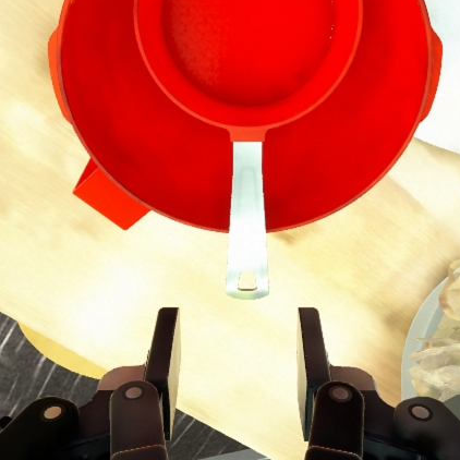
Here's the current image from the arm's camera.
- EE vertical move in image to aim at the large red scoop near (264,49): Up.
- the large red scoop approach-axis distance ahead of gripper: 0.102 metres.
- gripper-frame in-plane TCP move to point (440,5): Right 0.096 metres, then up 0.102 metres.
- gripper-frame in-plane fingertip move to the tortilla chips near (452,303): Right 0.131 metres, then down 0.074 metres.
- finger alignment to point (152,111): Left 0.043 metres, then up 0.053 metres.
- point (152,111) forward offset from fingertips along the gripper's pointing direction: 0.101 metres.
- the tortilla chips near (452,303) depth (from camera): 0.333 metres.
